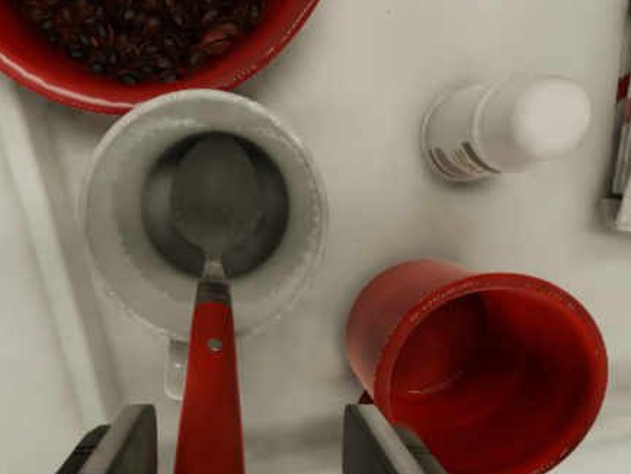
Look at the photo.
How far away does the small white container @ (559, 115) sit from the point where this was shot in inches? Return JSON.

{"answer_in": 7.7}

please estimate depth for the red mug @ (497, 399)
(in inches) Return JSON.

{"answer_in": 9.7}

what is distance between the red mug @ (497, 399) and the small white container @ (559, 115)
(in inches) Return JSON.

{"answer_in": 5.2}

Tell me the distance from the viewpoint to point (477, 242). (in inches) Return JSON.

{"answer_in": 10.8}

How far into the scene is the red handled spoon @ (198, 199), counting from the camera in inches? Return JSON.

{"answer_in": 8.8}

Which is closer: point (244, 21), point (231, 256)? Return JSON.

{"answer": "point (244, 21)"}

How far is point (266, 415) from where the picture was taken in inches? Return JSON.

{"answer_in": 10.5}

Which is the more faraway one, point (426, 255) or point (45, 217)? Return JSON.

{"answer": "point (426, 255)"}

